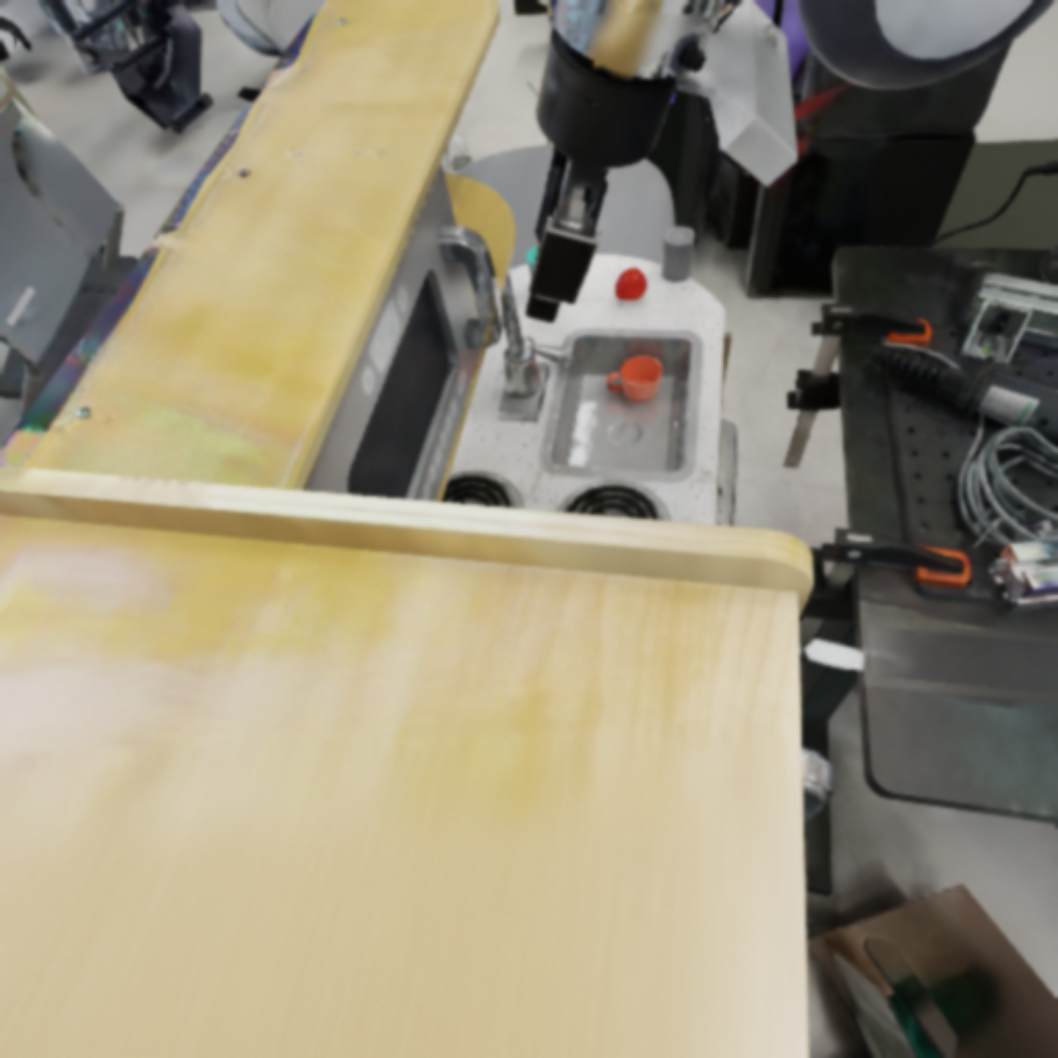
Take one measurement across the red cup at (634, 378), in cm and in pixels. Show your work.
Physical size ~ 6.3 cm
Edges: (626, 396), (647, 355)
Size in the image = sqrt((647 - 626)**2 + (396 - 355)**2) = 46 px
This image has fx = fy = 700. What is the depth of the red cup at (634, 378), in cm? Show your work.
Depth = focal length * physical size / size in the image = 700 * 6.3 / 46 = 95.9 cm
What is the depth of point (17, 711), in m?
0.258
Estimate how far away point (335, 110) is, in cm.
52.1
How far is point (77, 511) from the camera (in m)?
0.294
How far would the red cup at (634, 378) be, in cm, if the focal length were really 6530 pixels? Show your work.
Depth = focal length * physical size / size in the image = 6530 * 6.3 / 46 = 894.3 cm
